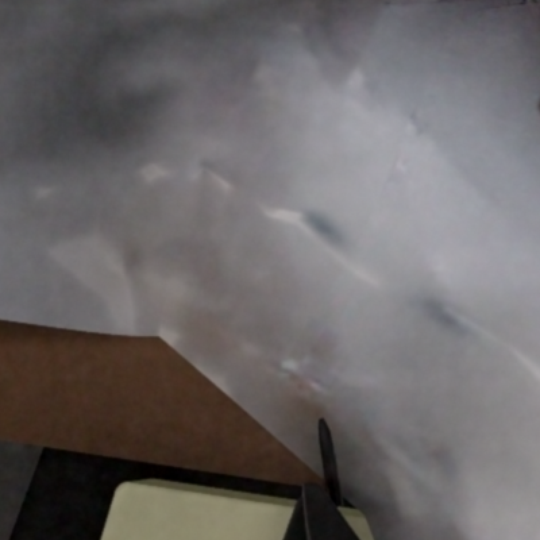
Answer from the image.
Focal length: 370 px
**Question:** Work out how far the point at [4, 524] is from the camera's viewpoint. Report lengths in centimetres. Reply in plain English.
**Answer:** The estimated depth of the point at [4, 524] from the camera is 41.7 centimeters.

**Question:** Between the point at [4, 524] and the point at [35, 454], what's the distance (centimetres)? Reply in plain English.
**Answer:** From the point at [4, 524] to the point at [35, 454] it is 6.6 centimeters.

**Question:** Taking depth into account, what's the distance between the point at [3, 470] and the point at [304, 523] (centimetres)? Reply in plain English.
**Answer:** Measured point to point, the point at [3, 470] and the point at [304, 523] are 47.3 centimeters apart.

**Question:** which of the point at [4, 501] and the point at [304, 523] does the camera see from farther away
Reply in plain English.
**Answer:** Of the point at [4, 501] and the point at [304, 523], the more remote from the camera is the point at [4, 501].

**Question:** distance from camera to the point at [3, 470] (centimetres)? Reply in plain English.
**Answer:** The camera's distance to the point at [3, 470] comes out to 40.5 centimeters.

**Question:** What's the distance to the point at [35, 454] from the camera position (centimetres)? Reply in plain English.
**Answer:** From the lens, the point at [35, 454] is about 45.3 centimeters away.

